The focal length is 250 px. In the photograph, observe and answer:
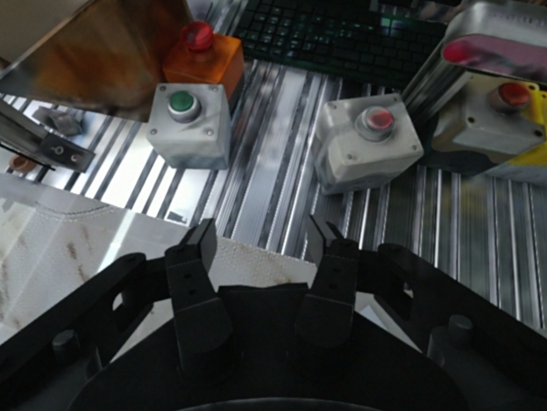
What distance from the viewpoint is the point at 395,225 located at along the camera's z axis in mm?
283

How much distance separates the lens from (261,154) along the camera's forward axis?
302mm

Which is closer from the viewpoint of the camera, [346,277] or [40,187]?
[346,277]

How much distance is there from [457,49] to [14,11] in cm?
33.8

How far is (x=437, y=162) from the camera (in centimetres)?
28.8

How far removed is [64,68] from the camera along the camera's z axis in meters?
0.17

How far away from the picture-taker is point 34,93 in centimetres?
16.5

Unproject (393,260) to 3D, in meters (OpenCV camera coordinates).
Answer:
(0.046, 0.020, 0.098)

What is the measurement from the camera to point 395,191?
0.967ft

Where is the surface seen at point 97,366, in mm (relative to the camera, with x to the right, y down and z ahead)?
(-49, 44, 70)

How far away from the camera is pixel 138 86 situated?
0.821ft

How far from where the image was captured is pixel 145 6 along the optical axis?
21.1 cm

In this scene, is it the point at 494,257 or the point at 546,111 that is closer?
the point at 546,111

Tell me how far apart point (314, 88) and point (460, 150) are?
0.19 metres

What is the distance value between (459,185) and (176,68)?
352 mm

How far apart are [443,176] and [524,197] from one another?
10.2 cm

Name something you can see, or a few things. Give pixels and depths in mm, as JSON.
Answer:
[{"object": "light grey button box", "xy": [361, 154], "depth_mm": 215}]

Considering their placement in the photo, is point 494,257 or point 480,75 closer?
point 480,75
